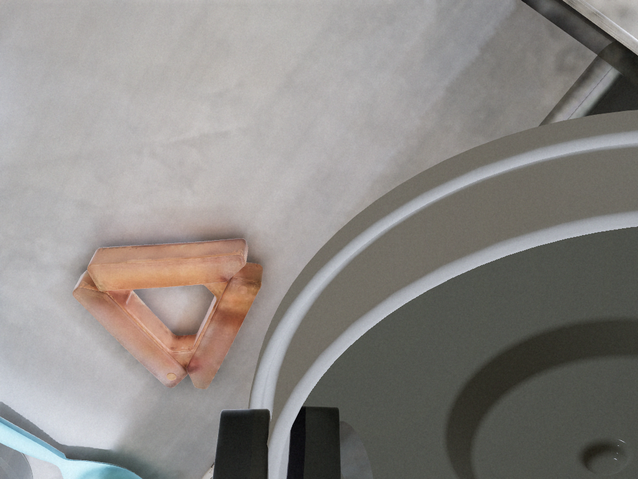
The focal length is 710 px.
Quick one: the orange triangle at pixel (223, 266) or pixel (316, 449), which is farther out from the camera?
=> the orange triangle at pixel (223, 266)
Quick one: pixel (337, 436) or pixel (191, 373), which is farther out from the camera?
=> pixel (191, 373)
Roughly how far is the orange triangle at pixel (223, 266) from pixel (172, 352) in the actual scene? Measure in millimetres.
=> ~60 millimeters
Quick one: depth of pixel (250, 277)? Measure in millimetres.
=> ~323 millimeters
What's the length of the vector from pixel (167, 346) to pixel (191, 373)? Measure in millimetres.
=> ~19 millimeters
